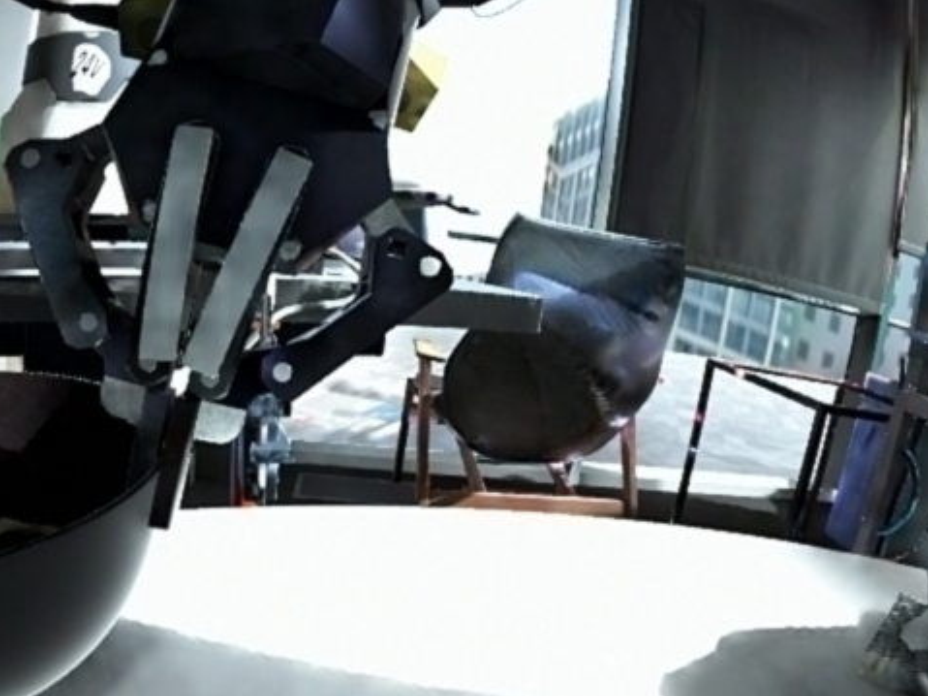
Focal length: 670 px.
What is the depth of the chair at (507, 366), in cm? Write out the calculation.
Physical span ≈ 69.9 cm
Edges: (414, 347), (648, 395)
Span in pixels = √((648 − 414)² + (395 − 347)²) = 239 px
Depth = focal length × physical span ÷ span in pixels = 670 × 69.9 ÷ 239 = 196.0 cm
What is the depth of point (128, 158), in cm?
15.2
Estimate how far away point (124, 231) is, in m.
0.49
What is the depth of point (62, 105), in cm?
39.4
